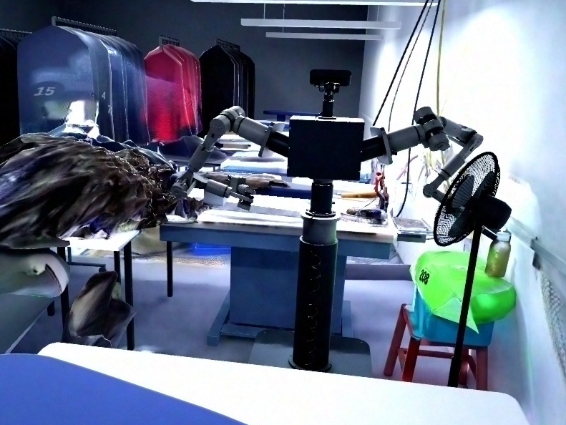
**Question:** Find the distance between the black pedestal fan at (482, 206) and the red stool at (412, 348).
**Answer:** 0.7 m

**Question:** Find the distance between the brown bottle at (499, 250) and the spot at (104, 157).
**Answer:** 1.7 m

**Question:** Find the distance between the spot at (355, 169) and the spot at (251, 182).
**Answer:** 0.8 m

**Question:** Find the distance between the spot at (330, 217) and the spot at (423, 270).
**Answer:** 0.6 m

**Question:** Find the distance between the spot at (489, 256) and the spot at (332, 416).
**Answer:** 1.3 m

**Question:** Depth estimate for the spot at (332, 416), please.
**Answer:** 1.1 m

